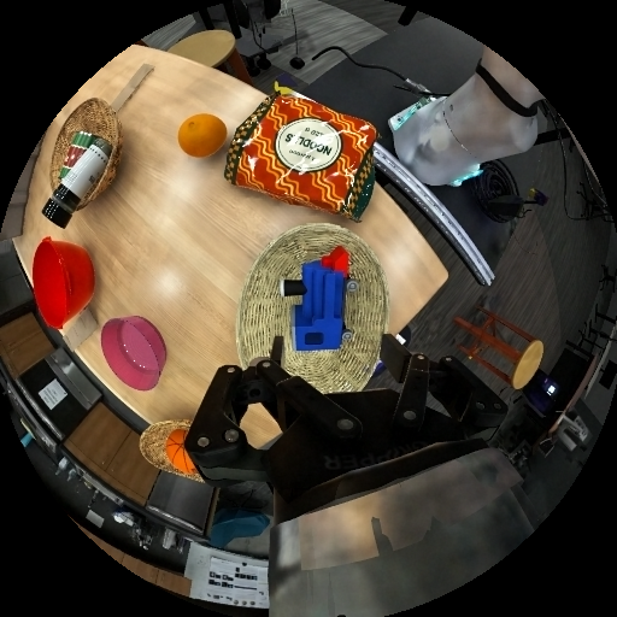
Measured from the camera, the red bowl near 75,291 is 18.4 cm away.
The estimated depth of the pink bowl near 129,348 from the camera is 27.5 cm.
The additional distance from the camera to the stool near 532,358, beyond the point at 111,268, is 54.3 cm.
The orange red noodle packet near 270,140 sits 17.8 cm from the camera.
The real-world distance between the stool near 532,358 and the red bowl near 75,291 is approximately 178.7 cm.
